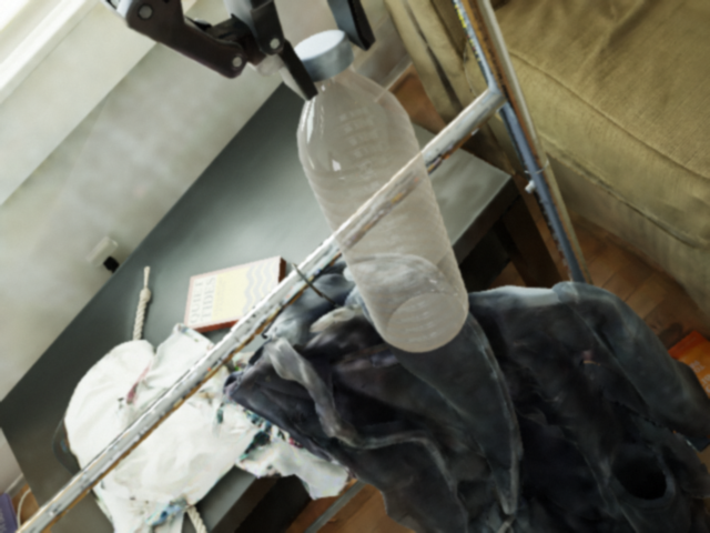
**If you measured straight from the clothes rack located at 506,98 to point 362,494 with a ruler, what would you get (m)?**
They're about 1.024 m apart.

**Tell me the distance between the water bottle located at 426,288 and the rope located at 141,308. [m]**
Looks like 0.935 m.

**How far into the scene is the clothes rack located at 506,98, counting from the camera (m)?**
Around 0.569 m.

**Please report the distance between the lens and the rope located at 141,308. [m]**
Somewhere near 1.229 m.

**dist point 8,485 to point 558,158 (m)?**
Roughly 1.626 m.

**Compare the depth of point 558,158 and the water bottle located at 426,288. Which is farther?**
Point 558,158, I'd say.

